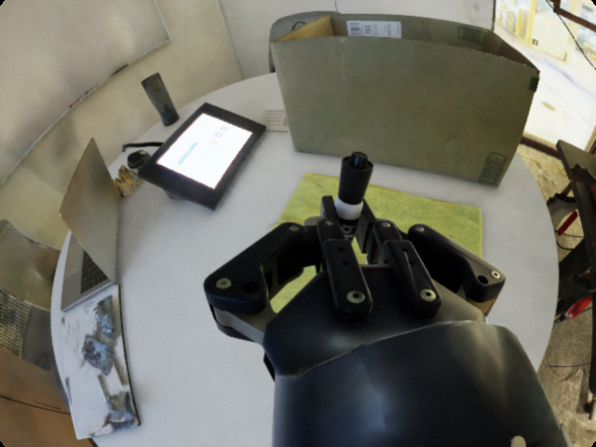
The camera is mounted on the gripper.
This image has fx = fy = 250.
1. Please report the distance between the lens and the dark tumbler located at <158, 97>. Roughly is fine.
75 centimeters
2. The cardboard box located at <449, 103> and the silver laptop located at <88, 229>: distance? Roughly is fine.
69 centimeters
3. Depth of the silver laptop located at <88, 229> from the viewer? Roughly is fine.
37 centimeters
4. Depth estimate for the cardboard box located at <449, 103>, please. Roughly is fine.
34 centimeters
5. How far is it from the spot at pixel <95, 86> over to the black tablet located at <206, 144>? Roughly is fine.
148 centimeters
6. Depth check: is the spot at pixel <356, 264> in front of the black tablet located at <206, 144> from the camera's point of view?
Yes
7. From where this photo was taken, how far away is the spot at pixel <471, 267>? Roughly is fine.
9 centimeters
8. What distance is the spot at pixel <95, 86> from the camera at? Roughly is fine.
115 centimeters
